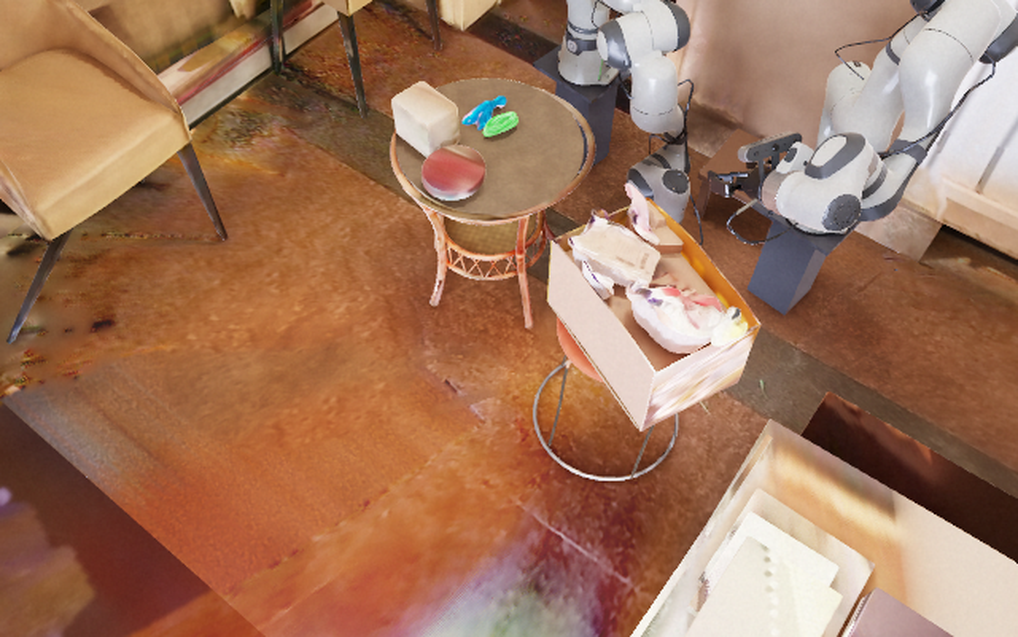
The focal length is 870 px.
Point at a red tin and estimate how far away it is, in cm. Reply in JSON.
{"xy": [460, 174], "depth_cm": 198.1}
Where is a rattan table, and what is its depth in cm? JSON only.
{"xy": [528, 171], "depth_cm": 205.6}
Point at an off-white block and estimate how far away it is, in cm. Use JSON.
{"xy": [411, 107], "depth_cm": 199.2}
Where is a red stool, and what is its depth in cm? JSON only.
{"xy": [578, 354], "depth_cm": 188.2}
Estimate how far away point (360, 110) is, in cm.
290.2
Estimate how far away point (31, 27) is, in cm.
225.1
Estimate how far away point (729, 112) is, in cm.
265.6
